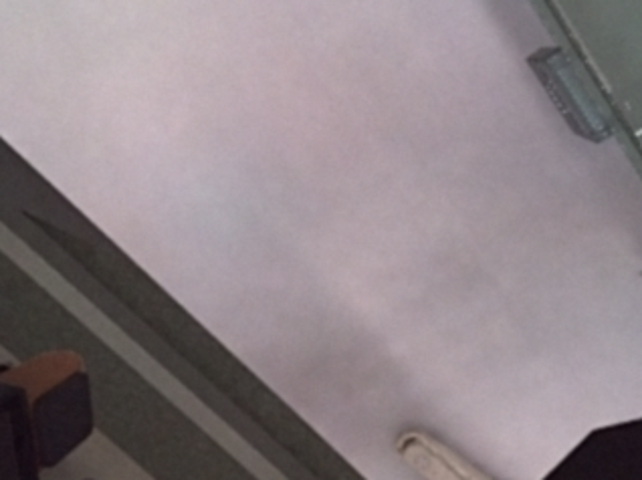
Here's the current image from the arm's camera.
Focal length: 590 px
Of point <150, 452> and point <324, 128>, which one is farther from the camera? point <150, 452>
Can you tell how far point <473, 228> is from the camera, in centimetres? No need to be exact. Leave out the unit. 21
Is point <624, 160> more distant from the camera than 9.1 centimetres? yes
how far away is point <443, 77> from the camera in this shot
I need it in centimetres. No need to be exact. Leave out the unit. 19
What is the depth value of point <509, 95>, in centimetres? No need to be exact. Leave out the unit. 19
How far away from the viewer does point <572, 134> sit, in centimetres? No need to be exact. Leave out the unit. 19
